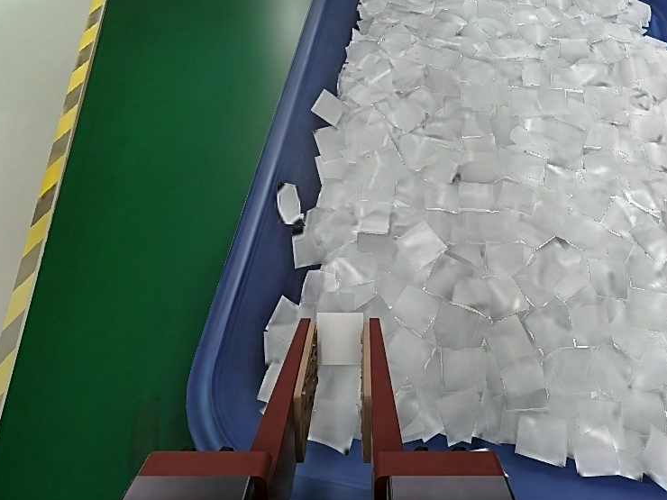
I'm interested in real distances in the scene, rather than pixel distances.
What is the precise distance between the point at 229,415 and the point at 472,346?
101 millimetres

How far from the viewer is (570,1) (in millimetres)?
261

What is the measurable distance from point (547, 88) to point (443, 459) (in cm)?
21.9

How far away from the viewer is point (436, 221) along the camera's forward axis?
20.9 centimetres

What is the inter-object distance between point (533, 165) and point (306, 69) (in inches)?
5.13

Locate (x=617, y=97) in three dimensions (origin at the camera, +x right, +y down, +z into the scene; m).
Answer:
(0.163, -0.087, 0.230)

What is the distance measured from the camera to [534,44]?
244mm

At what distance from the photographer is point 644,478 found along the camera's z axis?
186 mm

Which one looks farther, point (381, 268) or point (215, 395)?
point (381, 268)

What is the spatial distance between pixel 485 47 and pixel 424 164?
9.2 centimetres

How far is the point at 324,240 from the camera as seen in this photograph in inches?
8.54

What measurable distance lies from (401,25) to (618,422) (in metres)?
0.231

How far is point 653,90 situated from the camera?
9.17 inches

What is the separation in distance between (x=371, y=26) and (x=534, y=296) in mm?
186

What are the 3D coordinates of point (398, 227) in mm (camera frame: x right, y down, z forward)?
(33, -13, 210)

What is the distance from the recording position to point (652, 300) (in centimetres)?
19.5

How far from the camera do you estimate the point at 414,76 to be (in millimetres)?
234

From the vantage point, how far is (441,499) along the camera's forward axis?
3.44 inches

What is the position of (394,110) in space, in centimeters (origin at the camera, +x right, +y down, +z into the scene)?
(3.5, -7.8, 23.1)
